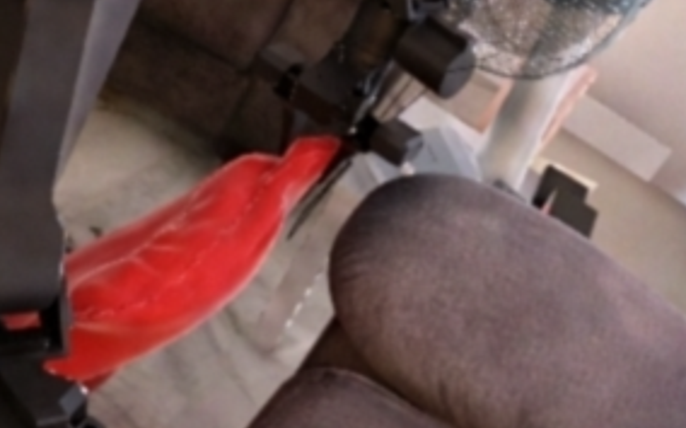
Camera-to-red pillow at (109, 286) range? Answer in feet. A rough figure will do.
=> approx. 3 ft
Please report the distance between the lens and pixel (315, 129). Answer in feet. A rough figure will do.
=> approx. 6 ft
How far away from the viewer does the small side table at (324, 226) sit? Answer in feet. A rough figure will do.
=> approx. 5 ft
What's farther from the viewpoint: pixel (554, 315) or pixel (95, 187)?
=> pixel (95, 187)
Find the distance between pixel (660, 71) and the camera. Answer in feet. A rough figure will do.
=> approx. 9 ft
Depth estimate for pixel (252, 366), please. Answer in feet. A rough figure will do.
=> approx. 6 ft
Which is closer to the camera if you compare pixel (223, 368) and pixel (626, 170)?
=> pixel (223, 368)
